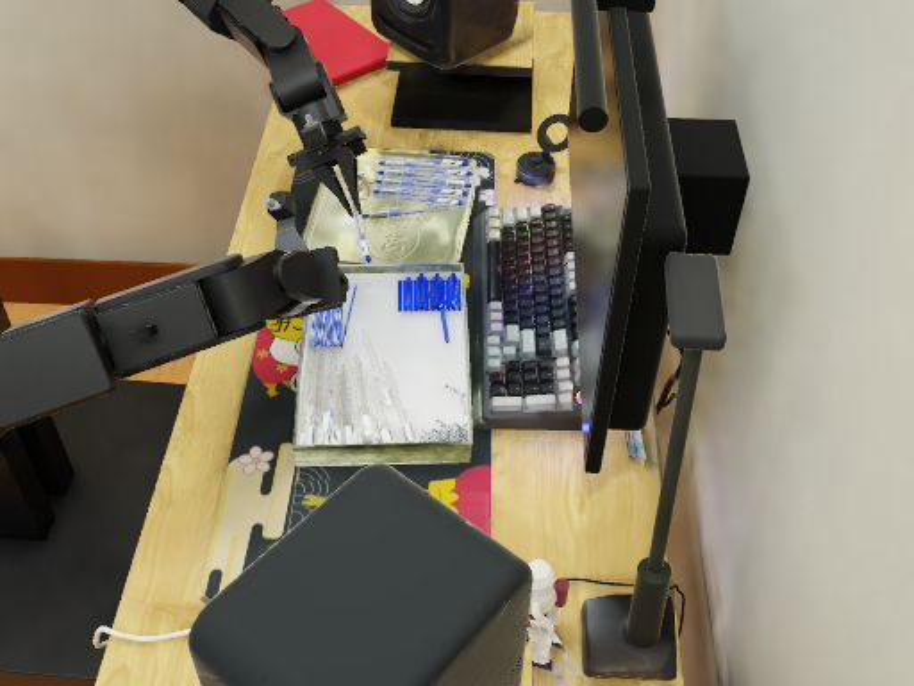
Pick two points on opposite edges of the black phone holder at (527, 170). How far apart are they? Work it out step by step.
True size: about 11.5 cm
Edge pixels: (528, 187), (558, 114)
Size in the image = sqrt((558 - 528)^2 + (187 - 114)^2) = 79 px
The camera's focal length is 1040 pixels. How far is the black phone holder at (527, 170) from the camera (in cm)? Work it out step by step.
Distance from the camera = focal length * true size / size in the image = 1040 * 11.5 / 79 = 151.4 cm
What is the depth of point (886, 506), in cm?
63.8
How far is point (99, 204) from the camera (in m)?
2.30
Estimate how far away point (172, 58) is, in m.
2.03
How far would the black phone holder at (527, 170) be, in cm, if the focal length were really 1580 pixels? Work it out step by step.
Distance from the camera = focal length * true size / size in the image = 1580 * 11.5 / 79 = 230.0 cm
